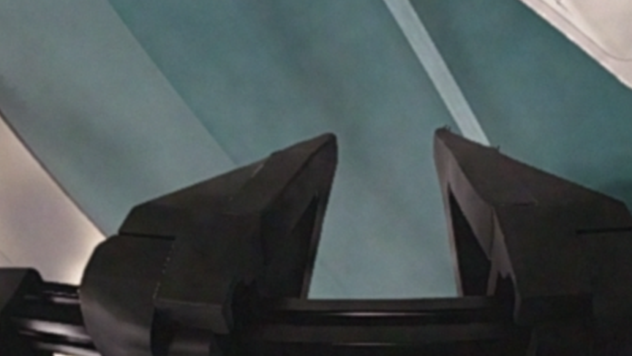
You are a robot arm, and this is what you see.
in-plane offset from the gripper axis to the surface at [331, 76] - left 0.029 m, down 0.057 m
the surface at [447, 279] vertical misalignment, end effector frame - down 0.225 m
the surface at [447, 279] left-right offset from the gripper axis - right 0.053 m
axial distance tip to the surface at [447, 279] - 0.154 m
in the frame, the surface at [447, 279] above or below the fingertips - below
